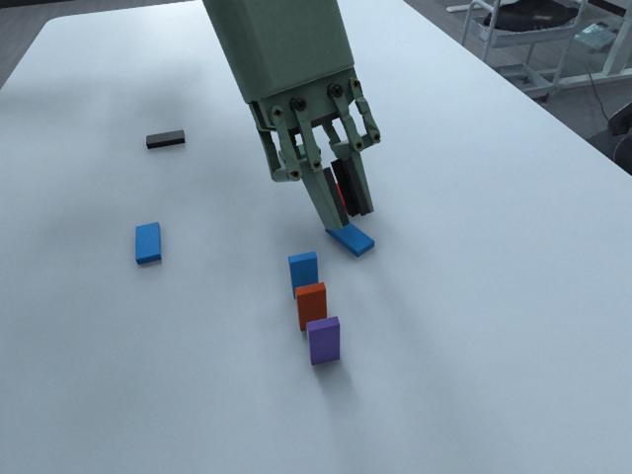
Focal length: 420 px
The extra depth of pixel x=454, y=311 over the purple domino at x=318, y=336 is 53 mm.
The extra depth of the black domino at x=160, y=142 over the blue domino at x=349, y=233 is 122 mm.
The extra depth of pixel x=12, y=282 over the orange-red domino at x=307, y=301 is 70 mm.
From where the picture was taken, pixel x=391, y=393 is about 273 mm away.
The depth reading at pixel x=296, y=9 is 293 mm.
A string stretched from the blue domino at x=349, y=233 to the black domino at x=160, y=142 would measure 269 mm.
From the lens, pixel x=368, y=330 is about 308 mm away.
